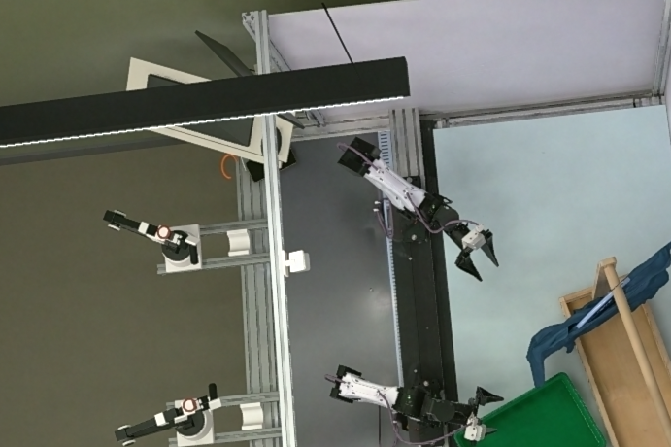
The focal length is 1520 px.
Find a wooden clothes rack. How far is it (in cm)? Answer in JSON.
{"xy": [637, 403], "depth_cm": 438.8}
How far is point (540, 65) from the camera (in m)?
4.272
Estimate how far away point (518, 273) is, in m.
4.490
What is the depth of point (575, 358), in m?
4.432
